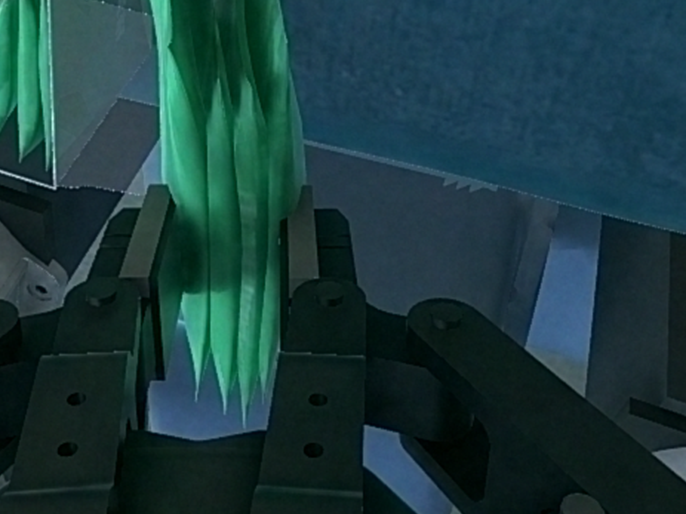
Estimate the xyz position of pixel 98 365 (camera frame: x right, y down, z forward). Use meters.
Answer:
(-0.033, 0.014, 0.126)

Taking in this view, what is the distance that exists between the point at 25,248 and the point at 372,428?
8.90 inches

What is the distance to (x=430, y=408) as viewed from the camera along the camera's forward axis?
14.8cm

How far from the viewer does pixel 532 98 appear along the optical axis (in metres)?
0.37

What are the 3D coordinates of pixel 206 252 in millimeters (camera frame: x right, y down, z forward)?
(-26, -1, 177)

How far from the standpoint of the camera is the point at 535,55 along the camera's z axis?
1.162 feet

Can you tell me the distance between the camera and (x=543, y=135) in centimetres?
38.3

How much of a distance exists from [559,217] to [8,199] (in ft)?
1.82

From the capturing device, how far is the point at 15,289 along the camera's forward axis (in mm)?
555

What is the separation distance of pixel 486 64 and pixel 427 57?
0.078ft

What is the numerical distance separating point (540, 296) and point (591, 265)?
0.08 meters

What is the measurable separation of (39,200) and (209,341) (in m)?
0.35

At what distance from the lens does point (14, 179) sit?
1.662 feet

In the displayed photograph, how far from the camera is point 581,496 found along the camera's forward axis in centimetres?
11.7

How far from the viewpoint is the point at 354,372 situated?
0.13m

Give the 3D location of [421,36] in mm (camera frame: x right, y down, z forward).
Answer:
(31, -88, 361)

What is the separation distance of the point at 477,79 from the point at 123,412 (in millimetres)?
278

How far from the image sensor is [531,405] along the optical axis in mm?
130
